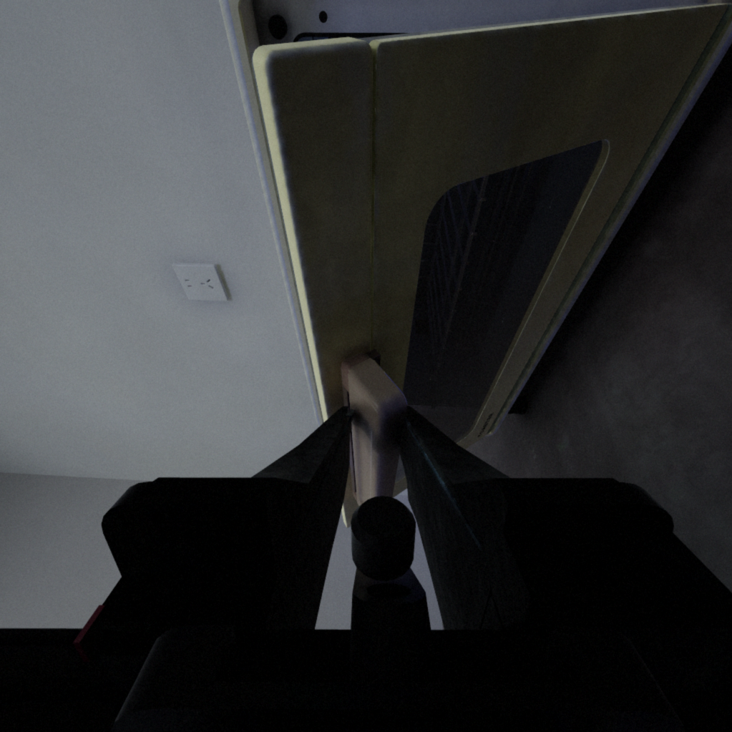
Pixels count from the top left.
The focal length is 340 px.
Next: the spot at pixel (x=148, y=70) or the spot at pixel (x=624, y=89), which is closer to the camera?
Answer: The spot at pixel (x=624, y=89), it seems.
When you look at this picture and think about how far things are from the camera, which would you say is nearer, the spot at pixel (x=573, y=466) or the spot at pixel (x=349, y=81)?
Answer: the spot at pixel (x=349, y=81)
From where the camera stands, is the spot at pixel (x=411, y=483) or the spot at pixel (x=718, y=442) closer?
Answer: Pretty sure it's the spot at pixel (x=411, y=483).
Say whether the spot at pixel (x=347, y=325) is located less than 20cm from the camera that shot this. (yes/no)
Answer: yes
